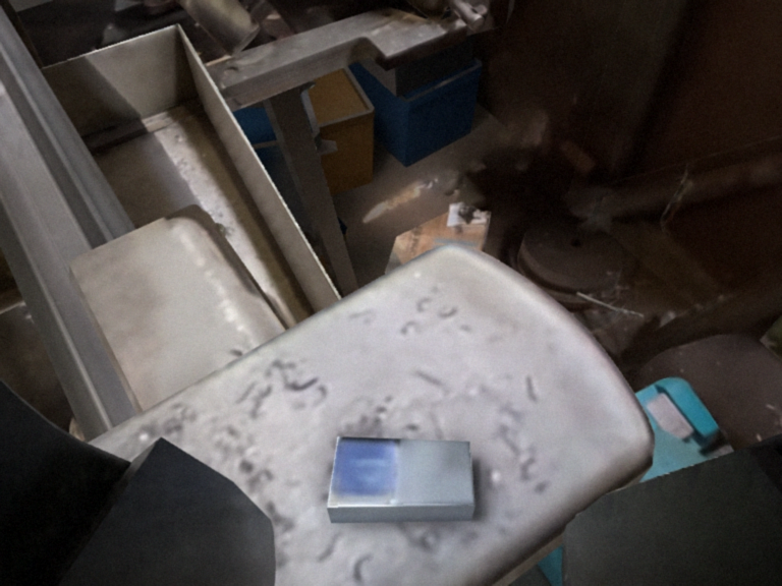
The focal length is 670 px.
**Question:** Does pixel <331, 350> sit on the left-hand side of the gripper in this picture? Yes or no?
**Answer:** yes

**Question:** Does pixel <340, 517> sit on the left-hand side of the gripper in this picture? Yes or no?
**Answer:** yes

**Question:** State the lateral offset of pixel <391, 554> with respect to the gripper tips. Use millimeters.
**Answer:** left: 3 mm

**Question:** State the up/down offset of pixel <340, 517> from the gripper's pointing line in the gripper's own frame. Use millimeters.
**Answer:** down: 25 mm

**Question:** how far forward must the claw go to be level with pixel <340, 517>
Use millimeters.
**Answer:** 32 mm

**Question:** Robot, how far forward along the gripper's pointing direction is pixel <331, 350> from your fingertips? Use millimeters.
**Answer:** 69 mm

**Question:** How far forward is pixel <391, 554>, measured from the fingertips along where the gripper points? Use millimeters.
**Answer:** 29 mm

